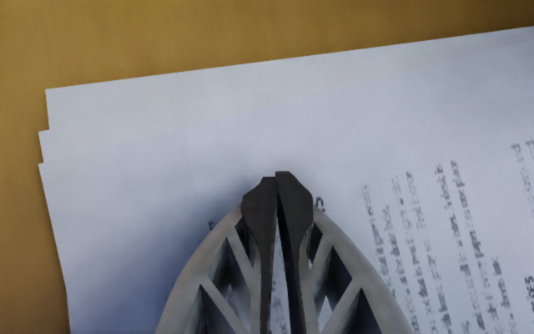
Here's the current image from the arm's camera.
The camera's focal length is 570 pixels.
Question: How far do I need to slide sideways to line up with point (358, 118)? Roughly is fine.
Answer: 1 inch to the right.

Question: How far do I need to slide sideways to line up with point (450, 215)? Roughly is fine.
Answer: 2 inches to the right.

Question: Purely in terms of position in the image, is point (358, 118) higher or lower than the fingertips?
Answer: In the image, point (358, 118) appears higher than the fingertips.

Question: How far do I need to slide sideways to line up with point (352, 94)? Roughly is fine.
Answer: 1 inch to the right.

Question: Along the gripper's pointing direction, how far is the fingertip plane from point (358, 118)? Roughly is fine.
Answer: 1 inch.

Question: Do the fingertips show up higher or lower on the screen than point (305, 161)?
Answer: The fingertips are lower in the picture.

